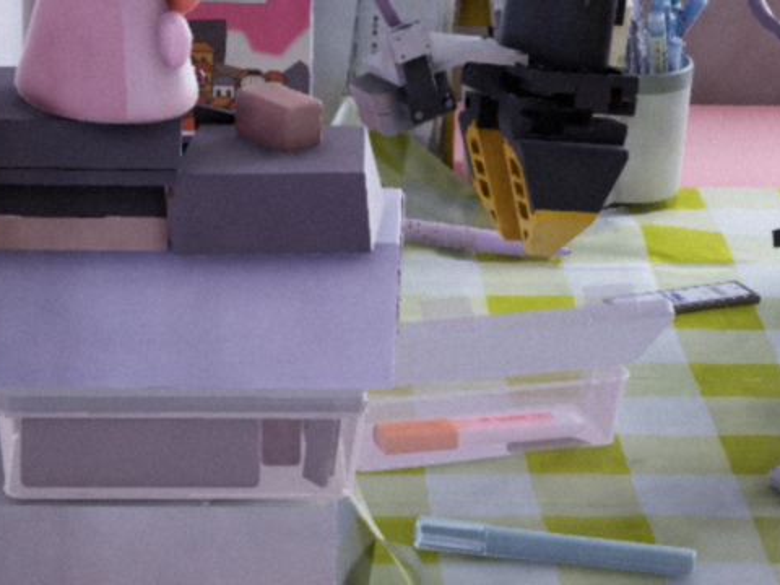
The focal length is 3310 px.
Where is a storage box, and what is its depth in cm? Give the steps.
Location: (184, 455)
Opposite edges: (1, 458), (358, 453)
Span in the image = sqrt((358 - 1)**2 + (458 - 453)**2) = 357 px
Real span ~ 15.6 cm
Depth = focal length * real span / span in the image = 3310 * 15.6 / 357 = 144.6 cm
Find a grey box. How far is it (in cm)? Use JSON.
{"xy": [215, 190], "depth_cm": 139.9}
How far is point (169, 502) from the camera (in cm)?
145.3
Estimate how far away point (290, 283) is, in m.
1.435
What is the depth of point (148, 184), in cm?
139.4
